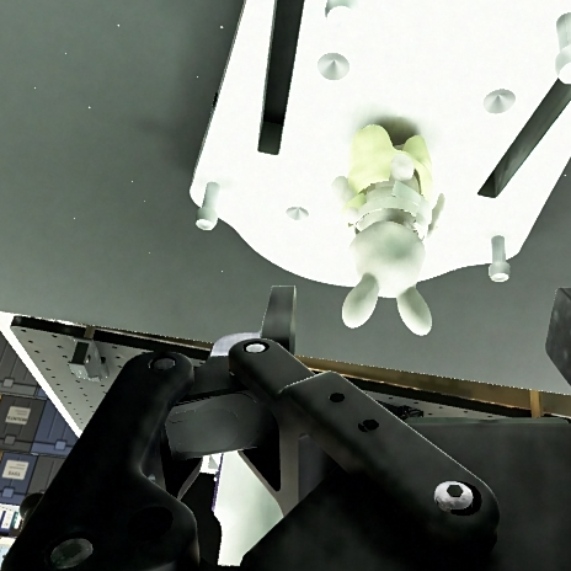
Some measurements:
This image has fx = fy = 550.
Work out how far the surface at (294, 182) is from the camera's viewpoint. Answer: 28.9 centimetres
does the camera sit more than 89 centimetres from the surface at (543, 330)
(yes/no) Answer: no
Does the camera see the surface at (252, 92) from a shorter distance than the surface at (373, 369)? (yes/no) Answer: yes
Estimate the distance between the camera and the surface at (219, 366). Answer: 12.3 centimetres
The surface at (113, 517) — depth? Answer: 7.3 centimetres
